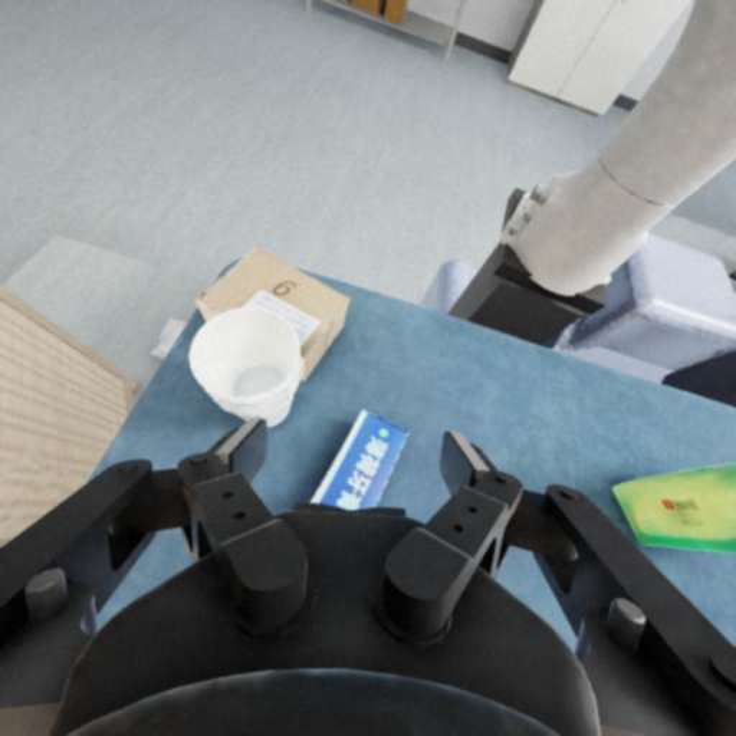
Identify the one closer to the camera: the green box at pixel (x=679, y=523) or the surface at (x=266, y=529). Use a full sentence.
From the camera's viewpoint, the closer of the green box at pixel (x=679, y=523) and the surface at (x=266, y=529) is the surface at (x=266, y=529).
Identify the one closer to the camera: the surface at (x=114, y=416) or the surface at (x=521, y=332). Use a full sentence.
From the camera's viewpoint, the closer of the surface at (x=114, y=416) and the surface at (x=521, y=332) is the surface at (x=521, y=332).
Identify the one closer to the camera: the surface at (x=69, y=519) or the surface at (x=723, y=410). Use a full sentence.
From the camera's viewpoint, the closer of the surface at (x=69, y=519) and the surface at (x=723, y=410) is the surface at (x=69, y=519).
